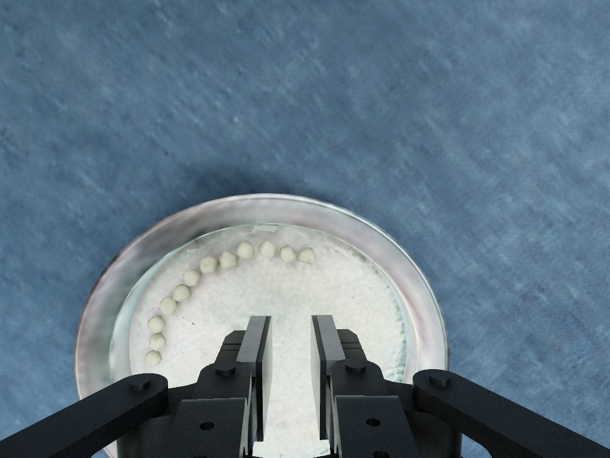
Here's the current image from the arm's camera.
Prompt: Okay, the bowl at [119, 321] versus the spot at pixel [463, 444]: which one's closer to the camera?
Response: The bowl at [119, 321]

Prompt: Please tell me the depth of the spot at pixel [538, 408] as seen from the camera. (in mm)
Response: Roughly 229 millimeters

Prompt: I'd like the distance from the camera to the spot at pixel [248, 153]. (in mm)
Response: Roughly 193 millimeters

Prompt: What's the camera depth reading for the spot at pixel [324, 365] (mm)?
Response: Roughly 118 millimeters

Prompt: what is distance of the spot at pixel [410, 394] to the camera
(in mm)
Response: Roughly 109 millimeters

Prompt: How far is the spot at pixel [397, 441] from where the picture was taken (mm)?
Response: Roughly 75 millimeters

